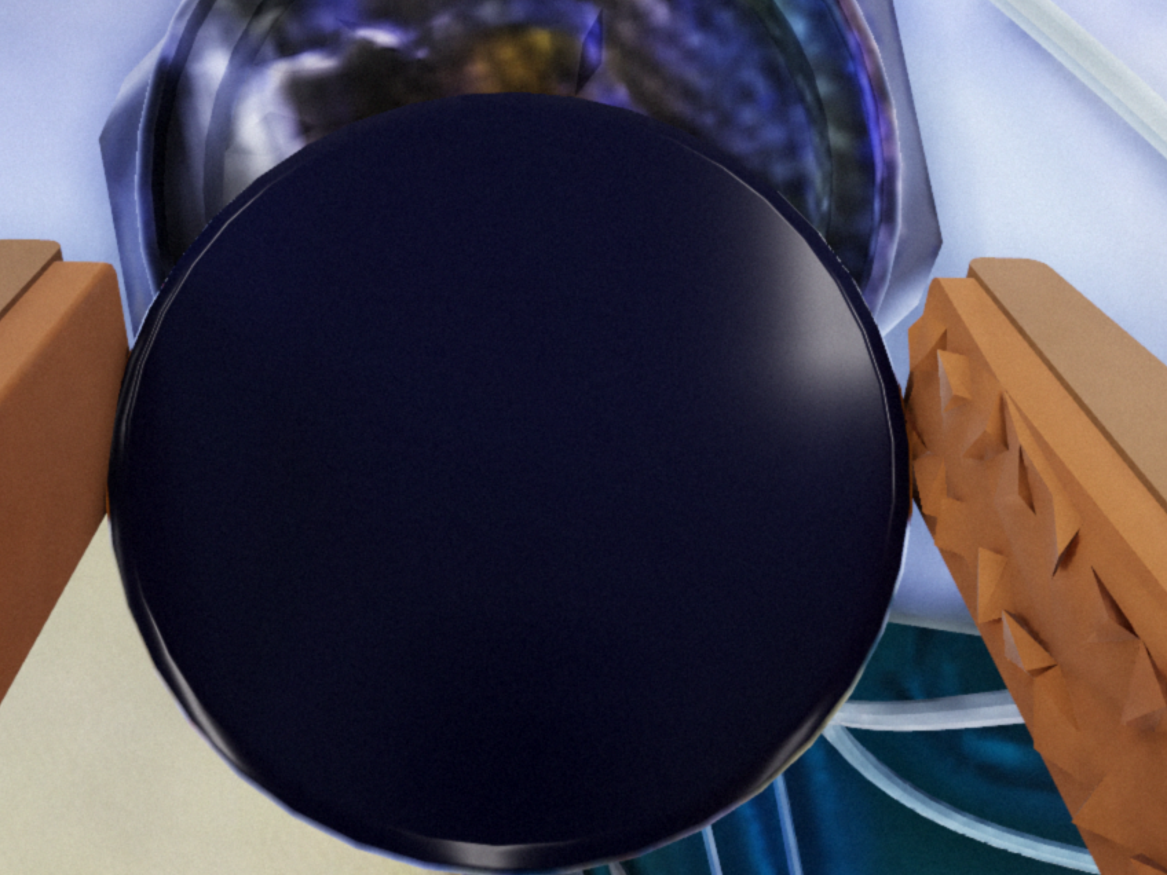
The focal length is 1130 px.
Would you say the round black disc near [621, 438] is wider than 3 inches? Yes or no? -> No.
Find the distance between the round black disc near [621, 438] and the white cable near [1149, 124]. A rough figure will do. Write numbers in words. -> Two inches.
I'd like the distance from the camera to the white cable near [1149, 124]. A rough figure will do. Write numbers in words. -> Three inches.
